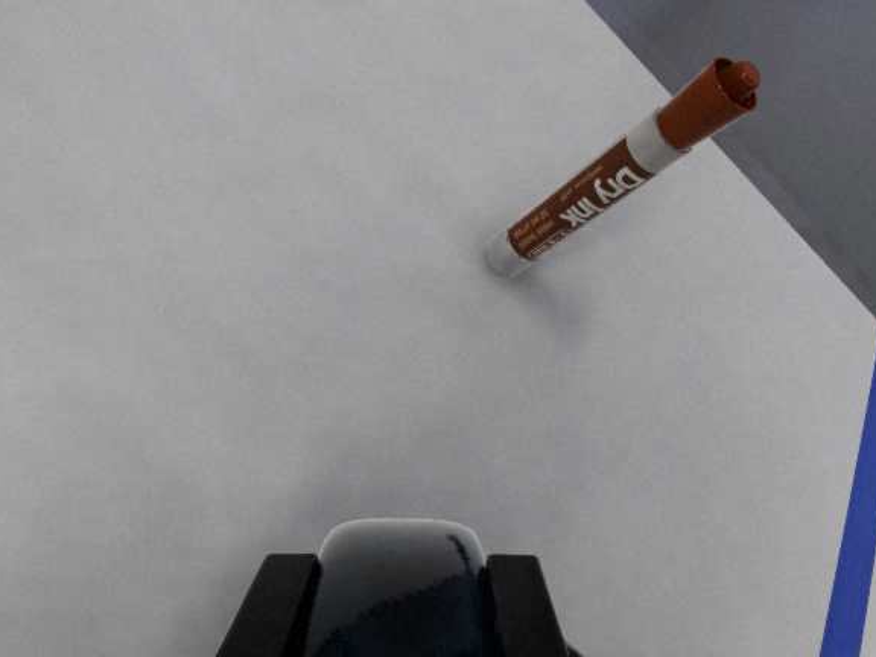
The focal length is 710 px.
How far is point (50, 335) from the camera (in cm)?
19.6
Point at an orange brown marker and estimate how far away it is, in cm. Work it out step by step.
Position in the image: (554, 219)
Opposite edges: (568, 178), (597, 217)
Apparent size = √((597 - 568)² + (217 - 178)²) = 49 px
Actual size ≈ 1.7 cm
Depth = focal length × actual size / apparent size = 710 × 1.7 / 49 = 24.6 cm
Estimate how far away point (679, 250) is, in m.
0.36
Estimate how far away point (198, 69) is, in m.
0.25
